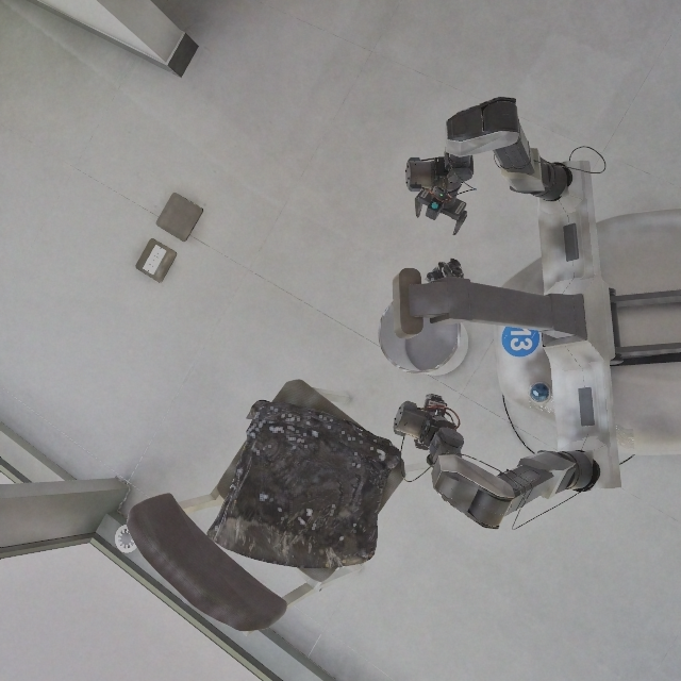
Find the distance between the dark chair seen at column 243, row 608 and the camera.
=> About 1.65 meters
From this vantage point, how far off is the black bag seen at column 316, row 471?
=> About 1.91 meters
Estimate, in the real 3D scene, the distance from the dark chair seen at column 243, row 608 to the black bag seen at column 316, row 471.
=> About 0.38 meters
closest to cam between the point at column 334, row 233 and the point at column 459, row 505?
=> The point at column 459, row 505
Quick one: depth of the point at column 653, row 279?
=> About 1.95 meters
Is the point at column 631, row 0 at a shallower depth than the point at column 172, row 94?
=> Yes
